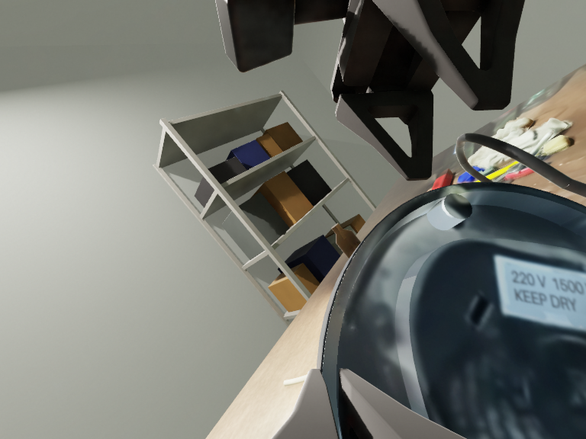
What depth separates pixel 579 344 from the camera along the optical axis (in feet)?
0.258

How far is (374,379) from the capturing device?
80 mm

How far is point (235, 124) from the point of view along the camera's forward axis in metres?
1.739

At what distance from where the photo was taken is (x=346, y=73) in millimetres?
155

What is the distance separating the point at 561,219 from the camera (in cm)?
10.6

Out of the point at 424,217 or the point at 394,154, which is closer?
the point at 424,217

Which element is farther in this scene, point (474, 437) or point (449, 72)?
point (449, 72)

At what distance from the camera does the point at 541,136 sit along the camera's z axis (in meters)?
0.506

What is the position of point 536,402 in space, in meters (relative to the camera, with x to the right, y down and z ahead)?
(0.072, 0.054, 0.072)

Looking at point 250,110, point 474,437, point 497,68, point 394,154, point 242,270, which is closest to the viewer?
point 474,437

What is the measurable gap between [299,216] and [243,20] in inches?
54.89

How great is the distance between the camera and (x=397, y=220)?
93 millimetres

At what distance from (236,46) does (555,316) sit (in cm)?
19.1

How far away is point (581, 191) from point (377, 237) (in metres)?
0.139

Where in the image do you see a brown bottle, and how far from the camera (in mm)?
(348,236), 647 mm

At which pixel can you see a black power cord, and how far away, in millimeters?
(487, 140), 162 millimeters

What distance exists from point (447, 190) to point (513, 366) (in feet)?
0.207

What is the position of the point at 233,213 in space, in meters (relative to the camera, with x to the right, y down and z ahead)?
(-0.334, -0.032, 1.344)

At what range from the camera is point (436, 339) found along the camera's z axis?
7.6cm
